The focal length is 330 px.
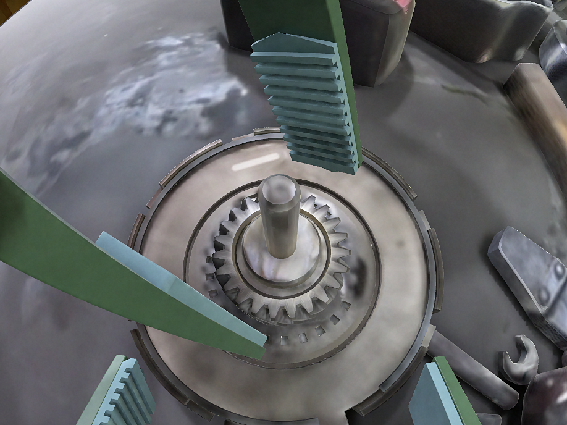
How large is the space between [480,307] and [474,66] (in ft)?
0.644

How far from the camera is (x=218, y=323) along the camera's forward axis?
6.1cm

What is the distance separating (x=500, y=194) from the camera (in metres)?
0.169

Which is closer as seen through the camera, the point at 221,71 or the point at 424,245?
the point at 424,245

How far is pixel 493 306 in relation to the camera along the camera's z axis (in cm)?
14.2

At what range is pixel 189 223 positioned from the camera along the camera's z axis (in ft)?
0.418

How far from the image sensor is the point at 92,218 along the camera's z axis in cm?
16.5

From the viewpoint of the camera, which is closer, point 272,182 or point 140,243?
point 272,182

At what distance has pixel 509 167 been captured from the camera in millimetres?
178

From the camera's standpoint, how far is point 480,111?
0.650 feet

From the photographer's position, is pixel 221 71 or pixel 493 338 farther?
pixel 221 71

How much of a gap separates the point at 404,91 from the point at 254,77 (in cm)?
10.3

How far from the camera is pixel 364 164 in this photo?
5.46 inches

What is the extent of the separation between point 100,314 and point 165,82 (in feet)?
0.517

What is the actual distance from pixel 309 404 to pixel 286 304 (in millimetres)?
39

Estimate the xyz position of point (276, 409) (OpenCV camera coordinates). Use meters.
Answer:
(-0.003, 0.067, 0.098)

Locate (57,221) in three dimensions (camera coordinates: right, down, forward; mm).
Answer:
(-23, 1, 28)
